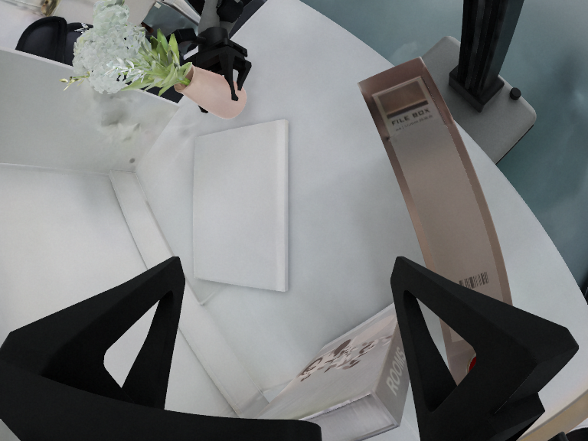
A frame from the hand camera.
Operator: Say the depth of the surface at (265, 244).
Robot: 503 mm
Operator: Range to the white rectangular slab at (244, 221)?
Robot: 522 mm
Operator: What's the z-distance of the pink vase at (217, 98) from the camera?
Robot: 410 mm
